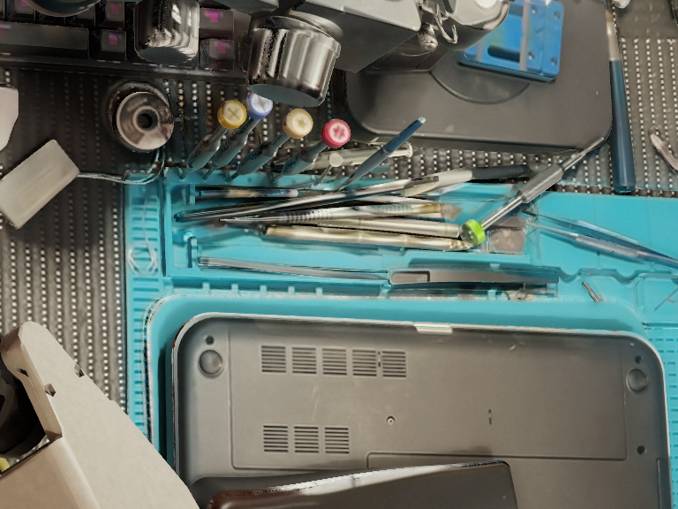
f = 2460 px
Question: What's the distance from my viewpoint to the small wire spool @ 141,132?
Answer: Maybe 1.53 m.

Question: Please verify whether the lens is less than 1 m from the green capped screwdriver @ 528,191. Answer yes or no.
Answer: No.

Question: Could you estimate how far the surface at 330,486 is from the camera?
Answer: The surface at 330,486 sits about 1.48 m away.

